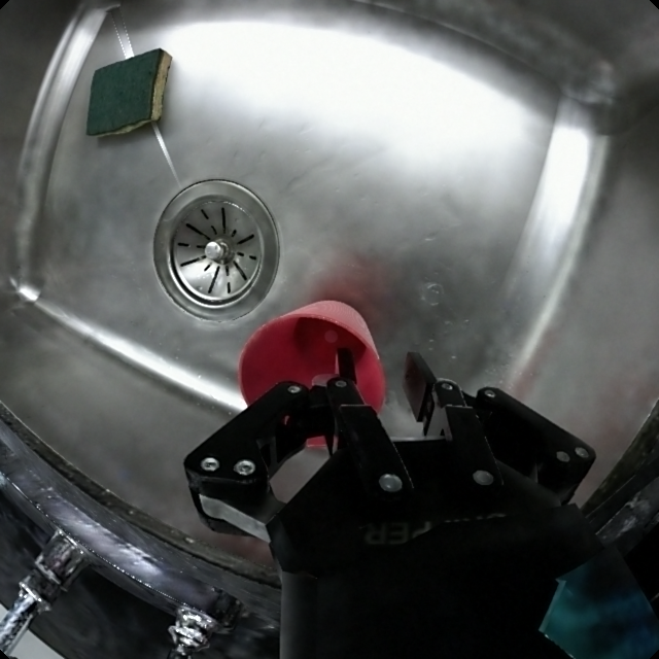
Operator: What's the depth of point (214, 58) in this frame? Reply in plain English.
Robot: It's about 178 mm away.
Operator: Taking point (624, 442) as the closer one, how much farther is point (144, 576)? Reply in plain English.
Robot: Point (144, 576) is 29 mm farther back.
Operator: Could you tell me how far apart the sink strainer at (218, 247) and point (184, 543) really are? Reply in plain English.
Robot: The distance is about 210 mm.
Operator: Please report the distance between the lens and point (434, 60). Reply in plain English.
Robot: Approximately 163 mm.
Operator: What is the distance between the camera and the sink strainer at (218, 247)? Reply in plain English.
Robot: 235 mm, roughly.
